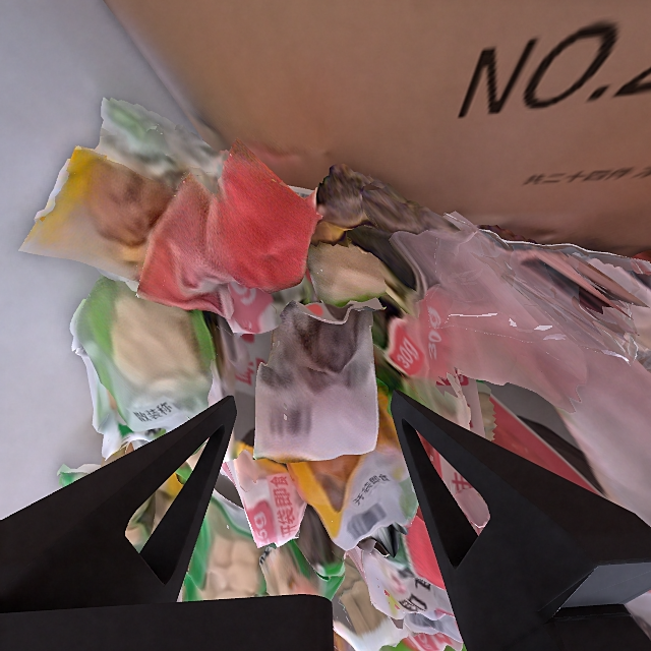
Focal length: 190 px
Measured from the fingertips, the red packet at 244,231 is 11.3 cm away.
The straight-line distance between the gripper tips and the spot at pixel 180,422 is 9.7 cm.
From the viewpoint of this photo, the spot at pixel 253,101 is 13.4 cm away.
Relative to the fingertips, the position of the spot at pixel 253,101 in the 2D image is higher.
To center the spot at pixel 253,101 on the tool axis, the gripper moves 3.8 cm left and 17.2 cm up.
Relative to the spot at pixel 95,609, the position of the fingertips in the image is higher.
